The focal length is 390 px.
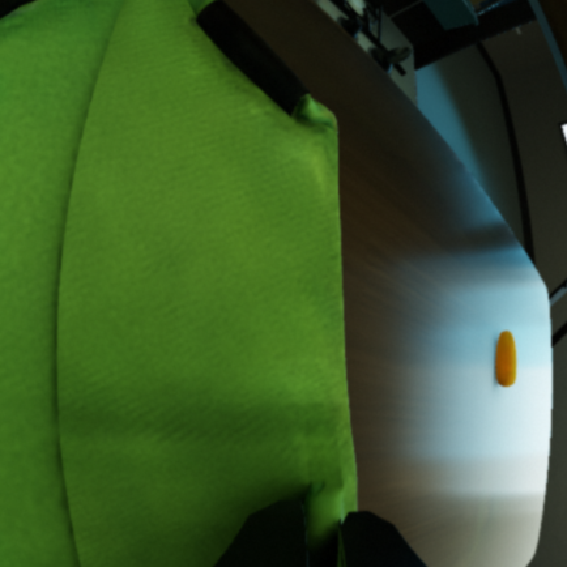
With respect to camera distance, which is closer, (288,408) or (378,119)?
(288,408)

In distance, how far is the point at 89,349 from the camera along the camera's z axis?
83 millimetres

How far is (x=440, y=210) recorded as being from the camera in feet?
0.810

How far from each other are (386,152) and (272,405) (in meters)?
0.167

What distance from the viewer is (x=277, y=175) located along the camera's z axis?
0.105 meters

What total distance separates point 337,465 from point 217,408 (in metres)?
0.032

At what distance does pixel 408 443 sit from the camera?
0.591ft

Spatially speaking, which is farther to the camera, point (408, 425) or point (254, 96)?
point (408, 425)

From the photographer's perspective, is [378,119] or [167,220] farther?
[378,119]

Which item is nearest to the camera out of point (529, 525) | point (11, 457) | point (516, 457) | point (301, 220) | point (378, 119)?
point (11, 457)

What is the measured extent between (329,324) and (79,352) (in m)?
0.064

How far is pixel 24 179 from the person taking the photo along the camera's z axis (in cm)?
8.1

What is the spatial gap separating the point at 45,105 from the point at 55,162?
0.018 metres

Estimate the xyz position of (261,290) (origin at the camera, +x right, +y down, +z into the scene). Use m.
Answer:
(-0.006, 0.002, 0.099)

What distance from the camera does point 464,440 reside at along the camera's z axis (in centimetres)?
22.8

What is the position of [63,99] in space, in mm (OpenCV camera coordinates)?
(-63, -50, 88)

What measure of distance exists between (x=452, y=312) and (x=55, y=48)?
0.818 ft

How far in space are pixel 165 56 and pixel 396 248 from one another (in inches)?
5.72

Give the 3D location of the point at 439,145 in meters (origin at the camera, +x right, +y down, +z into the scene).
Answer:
(0.120, -0.107, 0.269)

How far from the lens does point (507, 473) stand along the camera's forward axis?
0.963 feet

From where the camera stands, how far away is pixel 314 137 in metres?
0.109

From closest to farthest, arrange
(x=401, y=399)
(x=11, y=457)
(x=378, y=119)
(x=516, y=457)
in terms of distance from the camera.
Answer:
1. (x=11, y=457)
2. (x=401, y=399)
3. (x=378, y=119)
4. (x=516, y=457)

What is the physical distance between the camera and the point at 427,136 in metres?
0.256
